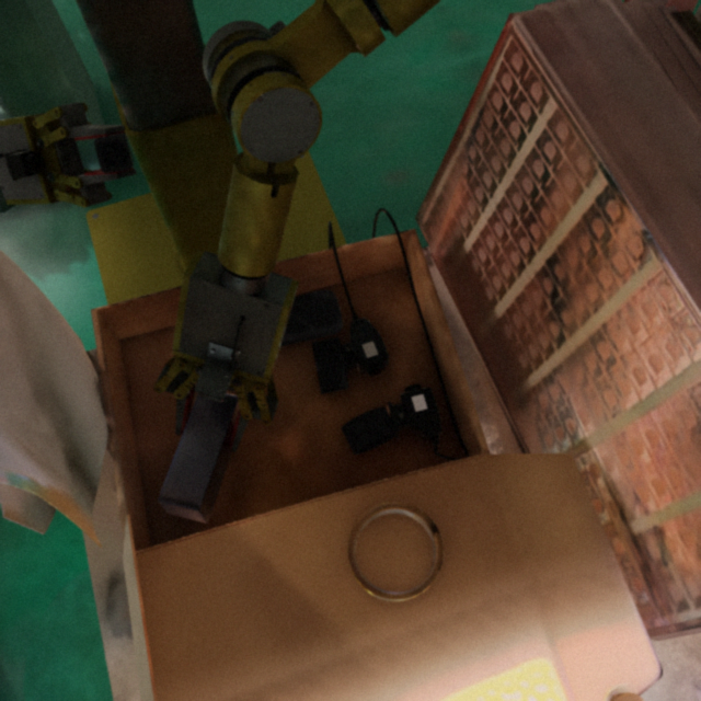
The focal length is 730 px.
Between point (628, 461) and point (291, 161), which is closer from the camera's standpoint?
point (291, 161)

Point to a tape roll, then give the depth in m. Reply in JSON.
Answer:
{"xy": [388, 596], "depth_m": 0.644}

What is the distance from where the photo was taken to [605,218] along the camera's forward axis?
60.3cm

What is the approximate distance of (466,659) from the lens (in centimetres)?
64.4

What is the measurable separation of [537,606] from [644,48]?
1.642 ft

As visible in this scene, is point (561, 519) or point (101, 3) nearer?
point (561, 519)

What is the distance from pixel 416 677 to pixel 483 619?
0.256 ft

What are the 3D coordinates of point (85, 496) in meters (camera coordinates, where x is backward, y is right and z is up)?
(-0.639, -0.232, -0.128)

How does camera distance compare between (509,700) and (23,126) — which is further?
(23,126)

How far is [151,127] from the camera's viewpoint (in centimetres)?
98.6

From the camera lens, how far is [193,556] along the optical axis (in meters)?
0.68

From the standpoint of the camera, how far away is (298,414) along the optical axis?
815 mm

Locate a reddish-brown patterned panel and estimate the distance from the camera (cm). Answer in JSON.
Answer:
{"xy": [440, 200], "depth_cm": 84.6}

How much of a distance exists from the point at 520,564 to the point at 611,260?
28.8cm

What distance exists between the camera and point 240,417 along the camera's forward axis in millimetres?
712

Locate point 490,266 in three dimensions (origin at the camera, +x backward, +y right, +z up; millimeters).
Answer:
(-779, 149, 90)

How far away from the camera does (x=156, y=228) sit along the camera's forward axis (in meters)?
1.54

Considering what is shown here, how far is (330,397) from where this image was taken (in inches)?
32.38

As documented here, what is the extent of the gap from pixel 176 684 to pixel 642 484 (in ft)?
1.45
